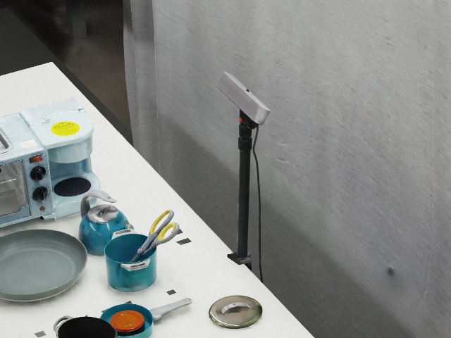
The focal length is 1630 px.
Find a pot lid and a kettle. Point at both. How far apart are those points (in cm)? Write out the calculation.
Pot lid: pixel (245, 310), depth ~ 340.0 cm
Kettle: pixel (94, 215), depth ~ 361.5 cm
Difference across the image ~ 38.3 cm
Depth difference = 361.5 - 340.0 = 21.5 cm
Straight-line distance = sqrt(difference across the image**2 + depth difference**2) = sqrt(38.3**2 + 21.5**2) = 43.9 cm
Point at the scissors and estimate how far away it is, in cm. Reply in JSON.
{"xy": [153, 241], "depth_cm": 348.7}
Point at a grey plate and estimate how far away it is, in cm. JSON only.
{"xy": [53, 255], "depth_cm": 361.5}
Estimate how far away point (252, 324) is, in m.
3.38
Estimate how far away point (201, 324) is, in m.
3.38
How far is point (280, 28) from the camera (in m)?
3.91
